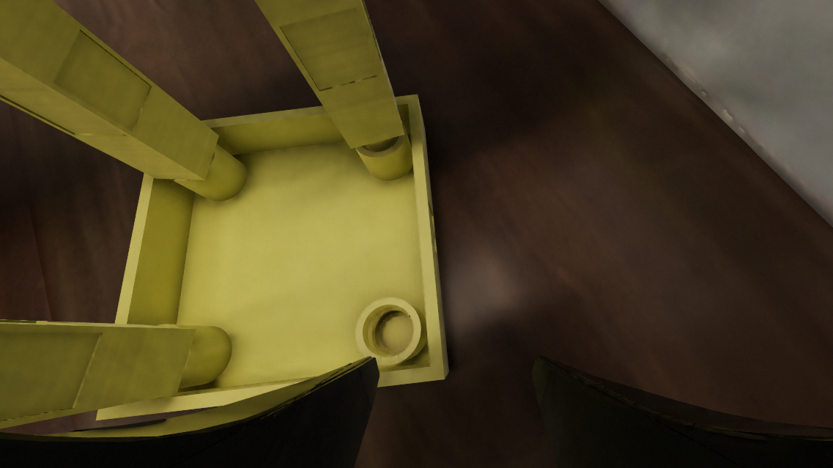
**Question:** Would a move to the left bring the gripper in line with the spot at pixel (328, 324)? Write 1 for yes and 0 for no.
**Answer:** 1

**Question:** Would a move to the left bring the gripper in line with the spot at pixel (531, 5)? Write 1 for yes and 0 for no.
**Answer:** 0

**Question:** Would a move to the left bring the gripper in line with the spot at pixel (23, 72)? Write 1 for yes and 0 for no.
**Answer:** 1

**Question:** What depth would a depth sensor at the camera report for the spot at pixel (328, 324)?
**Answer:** 0.165 m.

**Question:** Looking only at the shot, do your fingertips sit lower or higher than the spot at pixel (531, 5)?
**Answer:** Lower.

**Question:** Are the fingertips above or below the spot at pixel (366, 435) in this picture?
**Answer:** Above.

